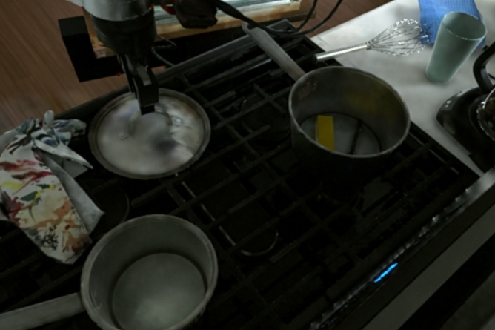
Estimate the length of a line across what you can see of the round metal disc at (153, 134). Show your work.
True size ≈ 19.5 cm
Edges: (89, 142), (210, 127)
Size in the image = √((210 − 89)² + (142 − 127)²) = 122 px
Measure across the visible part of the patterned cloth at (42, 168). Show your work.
True size ≈ 20.7 cm
Edges: (31, 117), (63, 263)
Size in the image = √((63 − 31)² + (263 − 117)²) = 149 px
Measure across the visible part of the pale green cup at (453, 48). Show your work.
True size ≈ 7.5 cm
Edges: (437, 36), (467, 58)
Size in the image = √((467 − 437)² + (58 − 36)²) = 37 px
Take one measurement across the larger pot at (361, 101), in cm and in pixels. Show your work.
True size ≈ 15.9 cm
Edges: (294, 154), (330, 66)
Size in the image = √((330 − 294)² + (154 − 66)²) = 95 px
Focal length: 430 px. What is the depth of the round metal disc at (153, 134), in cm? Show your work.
Depth = focal length × true size / size in the image = 430 × 19.5 / 122 = 68.7 cm
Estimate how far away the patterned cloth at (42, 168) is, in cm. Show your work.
Depth = focal length × true size / size in the image = 430 × 20.7 / 149 = 59.7 cm
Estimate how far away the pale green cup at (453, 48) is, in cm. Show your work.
Depth = focal length × true size / size in the image = 430 × 7.5 / 37 = 87.2 cm
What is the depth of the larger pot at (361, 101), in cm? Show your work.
Depth = focal length × true size / size in the image = 430 × 15.9 / 95 = 72.0 cm
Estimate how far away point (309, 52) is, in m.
0.951
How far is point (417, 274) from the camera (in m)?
0.366
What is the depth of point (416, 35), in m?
1.023
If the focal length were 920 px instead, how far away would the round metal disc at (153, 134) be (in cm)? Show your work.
Depth = focal length × true size / size in the image = 920 × 19.5 / 122 = 147.0 cm
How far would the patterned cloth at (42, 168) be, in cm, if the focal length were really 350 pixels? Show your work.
Depth = focal length × true size / size in the image = 350 × 20.7 / 149 = 48.6 cm
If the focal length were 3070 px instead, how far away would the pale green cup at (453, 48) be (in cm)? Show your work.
Depth = focal length × true size / size in the image = 3070 × 7.5 / 37 = 622.3 cm
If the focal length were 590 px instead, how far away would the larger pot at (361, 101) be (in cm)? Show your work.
Depth = focal length × true size / size in the image = 590 × 15.9 / 95 = 98.7 cm
